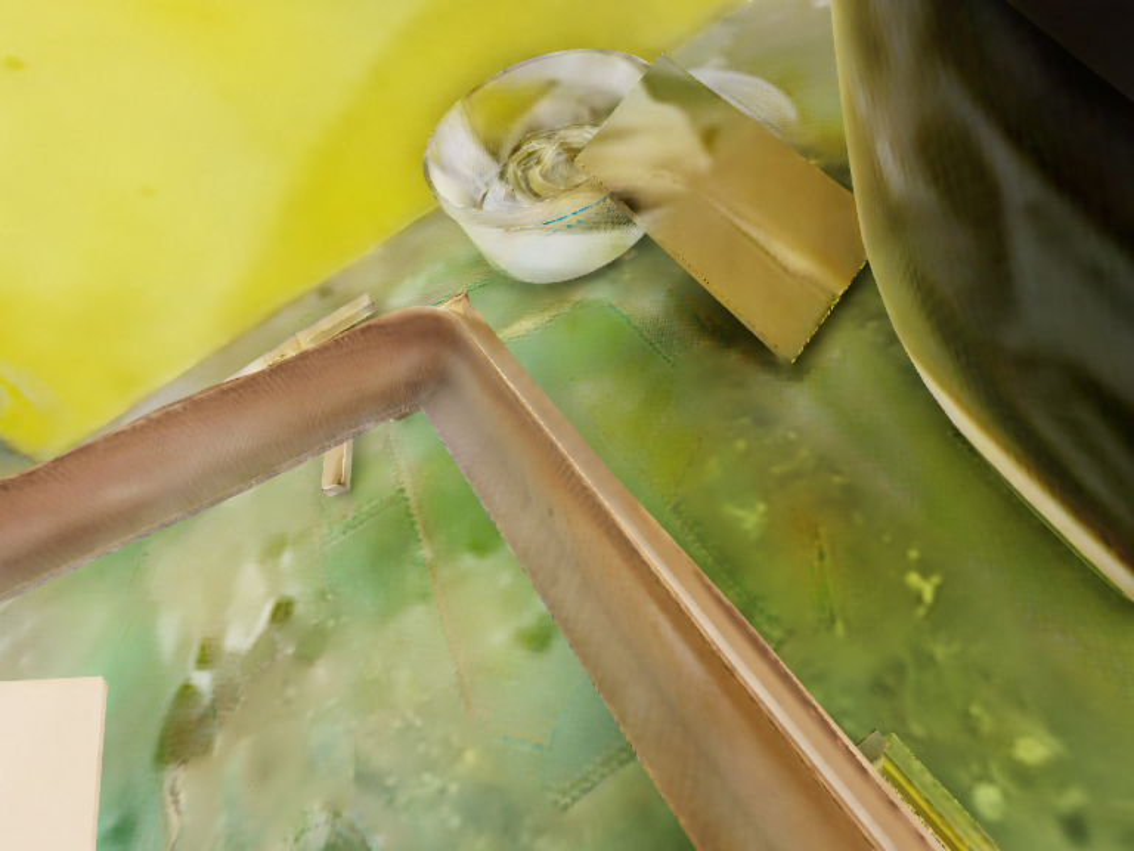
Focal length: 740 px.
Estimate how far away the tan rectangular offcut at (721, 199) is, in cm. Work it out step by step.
True size ≈ 8.5 cm
Edges: (614, 111), (841, 296)
Size in the image = sqrt((841 - 614)^2 + (296 - 111)^2) = 293 px
Distance = focal length * true size / size in the image = 740 * 8.5 / 293 = 21.5 cm
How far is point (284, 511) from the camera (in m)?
0.224
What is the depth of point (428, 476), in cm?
21.5
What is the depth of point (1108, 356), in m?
0.105
